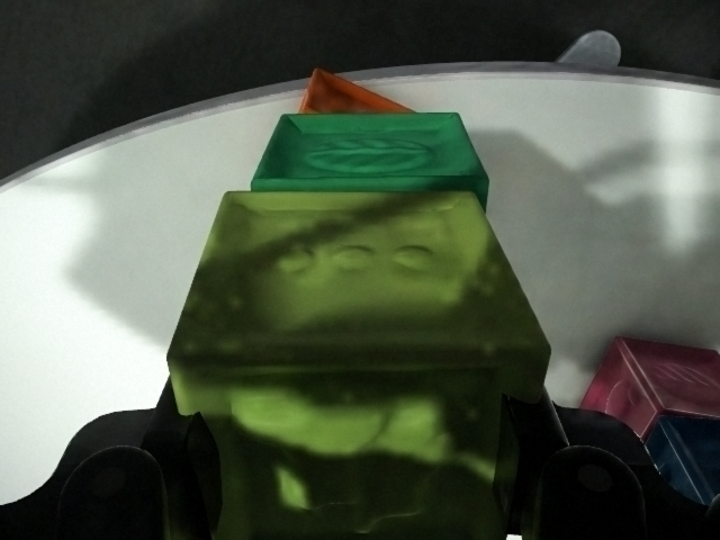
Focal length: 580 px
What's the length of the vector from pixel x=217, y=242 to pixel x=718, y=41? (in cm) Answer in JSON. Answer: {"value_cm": 104.8}
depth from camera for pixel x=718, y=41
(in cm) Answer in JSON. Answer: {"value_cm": 90.3}
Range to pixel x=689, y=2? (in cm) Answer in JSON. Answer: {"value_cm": 87.6}
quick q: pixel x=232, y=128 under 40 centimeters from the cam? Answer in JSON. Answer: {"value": true}
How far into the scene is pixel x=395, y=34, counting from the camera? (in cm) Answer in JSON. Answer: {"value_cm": 91.3}
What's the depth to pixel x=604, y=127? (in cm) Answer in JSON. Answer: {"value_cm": 23.3}
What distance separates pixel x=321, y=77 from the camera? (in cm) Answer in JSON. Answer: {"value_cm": 21.5}
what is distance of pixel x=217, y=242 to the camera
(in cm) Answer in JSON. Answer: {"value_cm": 10.5}
